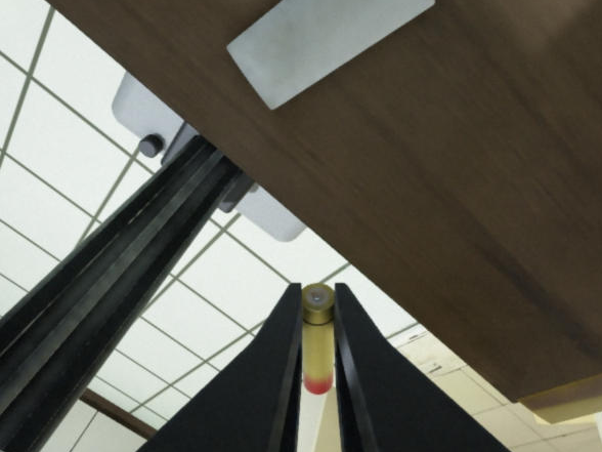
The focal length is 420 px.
The z-distance from the camera to the white flat rectangular block located at column 308, row 23 is 133mm.
The camera sees point column 235, row 101 at a depth of 159mm.
In the real scene, point column 235, row 101 and the white flat rectangular block located at column 308, row 23 are separated by 41mm, point to point.
Point column 459, row 279 and point column 311, row 113 are 96mm apart.
Measured from the camera, point column 380, row 48 is 135mm away.
The camera is separated from point column 459, row 279 by 182mm.
From where the picture was taken, point column 307, row 90 is about 149mm away.
